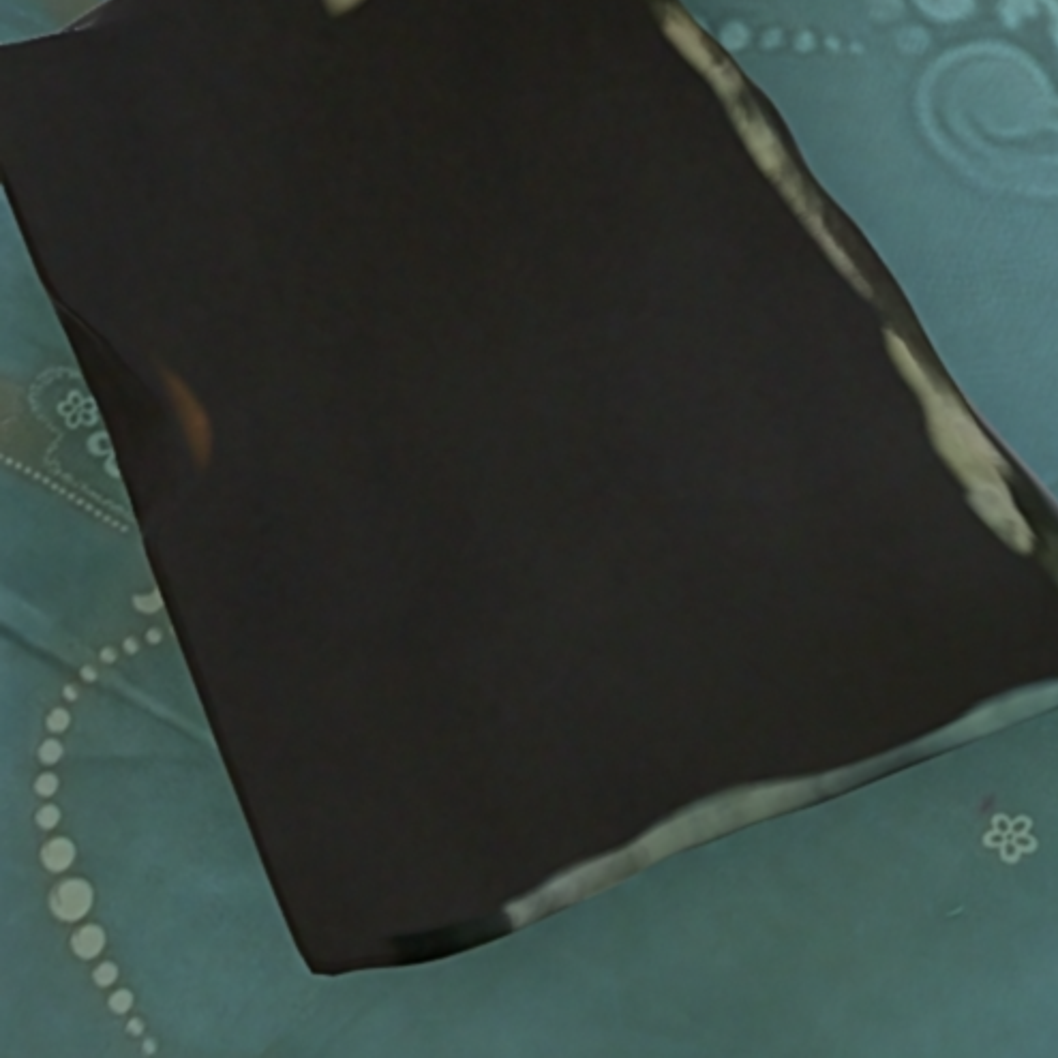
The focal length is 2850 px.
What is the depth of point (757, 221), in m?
1.01
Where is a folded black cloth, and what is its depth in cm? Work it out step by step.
Location: (482, 232)
Endpoints: (141, 533), (864, 235)
Apparent span = √((864 − 141)² + (533 − 235)²) = 782 px
Actual span ≈ 27.1 cm
Distance = focal length × actual span / apparent span = 2850 × 27.1 / 782 = 98.8 cm
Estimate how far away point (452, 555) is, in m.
0.97
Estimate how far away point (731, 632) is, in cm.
98.3
